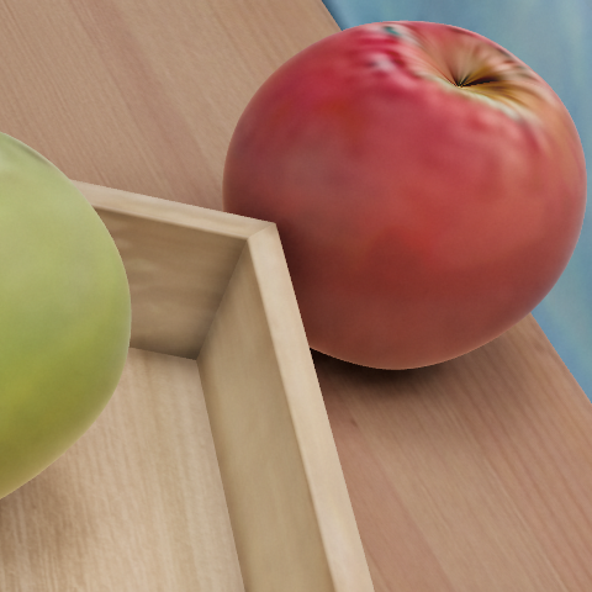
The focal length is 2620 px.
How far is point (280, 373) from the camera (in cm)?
51.7
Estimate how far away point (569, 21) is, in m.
0.99
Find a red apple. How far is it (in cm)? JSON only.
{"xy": [369, 174], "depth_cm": 55.1}
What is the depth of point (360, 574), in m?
0.47
